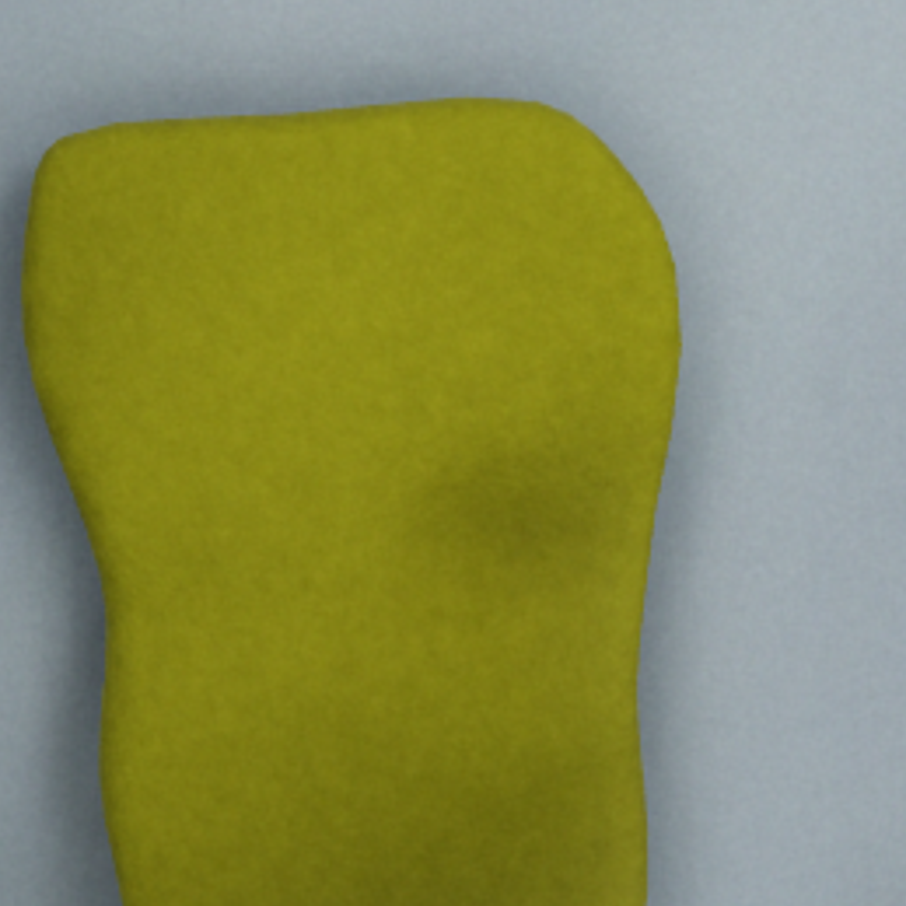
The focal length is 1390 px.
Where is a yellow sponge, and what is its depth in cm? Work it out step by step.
Pixel: (425, 774)
Edge pixels: (102, 597), (657, 504)
Size in the image = sqrt((657 - 102)^2 + (597 - 504)^2) = 563 px
Actual size ≈ 5.6 cm
Distance from the camera = focal length * actual size / size in the image = 1390 * 5.6 / 563 = 13.8 cm
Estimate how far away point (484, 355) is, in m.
0.13
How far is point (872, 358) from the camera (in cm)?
15.0
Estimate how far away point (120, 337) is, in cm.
13.0
